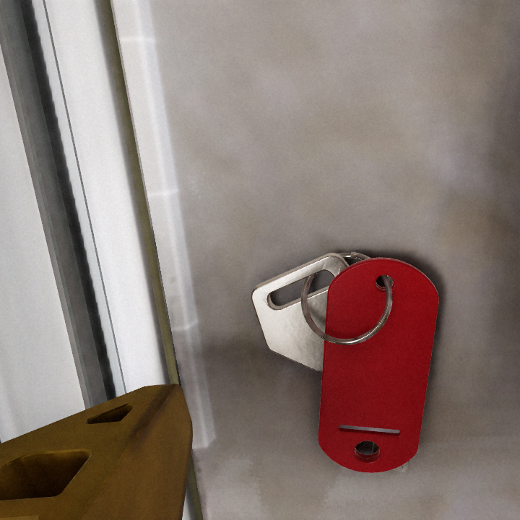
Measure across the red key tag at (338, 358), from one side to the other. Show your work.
Actual size ≈ 3.3 cm
Opposite edges: (270, 349), (428, 372)
Size in pixels = √((428 − 270)² + (372 − 349)²) = 160 px
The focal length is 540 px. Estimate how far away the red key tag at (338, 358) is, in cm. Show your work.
Depth = focal length × actual size ÷ size in pixels = 540 × 3.3 ÷ 160 = 11.1 cm
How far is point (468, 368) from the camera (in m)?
0.118
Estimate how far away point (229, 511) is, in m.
0.127
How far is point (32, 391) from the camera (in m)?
0.117
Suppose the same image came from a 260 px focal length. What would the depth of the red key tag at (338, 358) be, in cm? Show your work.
Depth = focal length × actual size ÷ size in pixels = 260 × 3.3 ÷ 160 = 5.4 cm
